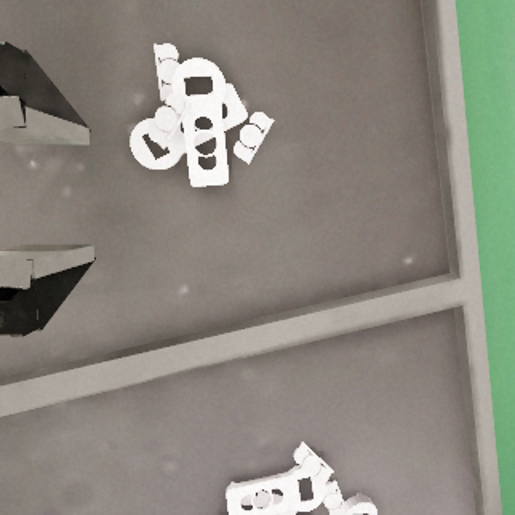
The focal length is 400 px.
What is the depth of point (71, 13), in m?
0.185
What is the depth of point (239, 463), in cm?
23.9
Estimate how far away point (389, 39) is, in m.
0.207
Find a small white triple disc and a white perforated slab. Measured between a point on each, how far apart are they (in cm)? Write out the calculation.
Small white triple disc: at (253, 131), depth ≈ 20.3 cm
White perforated slab: at (202, 106), depth ≈ 18.9 cm
Offset in the image plane ≈ 2.4 cm
Depth offset = 20.3 - 18.9 = 1.4 cm
Total distance = sqrt(offset in the image plane^2 + depth offset^2) = sqrt(2.4^2 + 1.4^2) = 2.8 cm
